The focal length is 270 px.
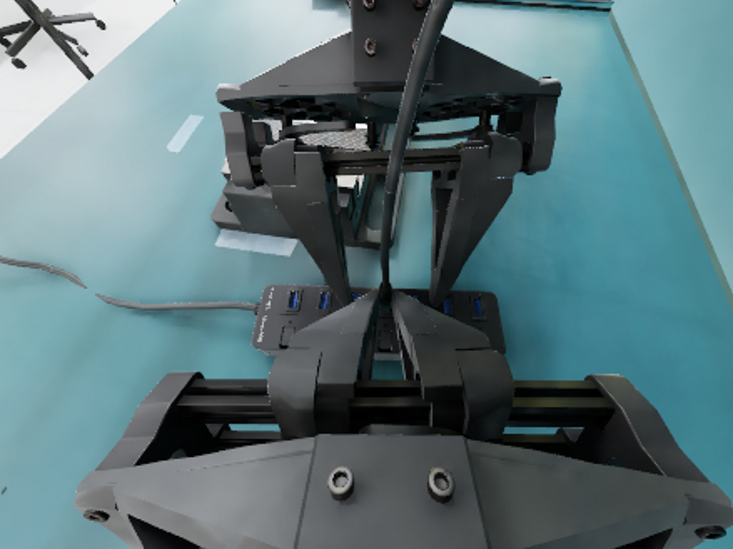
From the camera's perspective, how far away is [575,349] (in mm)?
186

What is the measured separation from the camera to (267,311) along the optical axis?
0.182m

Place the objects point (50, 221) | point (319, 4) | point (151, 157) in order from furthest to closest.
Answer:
point (319, 4), point (151, 157), point (50, 221)

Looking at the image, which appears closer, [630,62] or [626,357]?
[626,357]

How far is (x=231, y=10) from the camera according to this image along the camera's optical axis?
46.3 centimetres

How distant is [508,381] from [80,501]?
108 mm

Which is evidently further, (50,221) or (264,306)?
(50,221)

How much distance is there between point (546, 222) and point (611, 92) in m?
0.242

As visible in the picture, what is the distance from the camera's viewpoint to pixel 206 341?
0.662ft

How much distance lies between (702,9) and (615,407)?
48.1 cm

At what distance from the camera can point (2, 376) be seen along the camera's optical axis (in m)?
0.197

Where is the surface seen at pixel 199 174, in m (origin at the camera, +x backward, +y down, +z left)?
(-0.286, -0.100, 0.169)

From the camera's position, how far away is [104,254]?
9.56 inches

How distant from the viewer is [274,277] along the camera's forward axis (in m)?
0.225

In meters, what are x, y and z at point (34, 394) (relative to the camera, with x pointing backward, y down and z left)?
(-0.190, 0.083, 0.226)

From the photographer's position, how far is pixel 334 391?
7.7cm

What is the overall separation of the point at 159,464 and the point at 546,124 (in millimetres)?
180

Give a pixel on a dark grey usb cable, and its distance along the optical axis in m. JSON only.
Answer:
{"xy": [404, 117], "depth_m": 0.062}
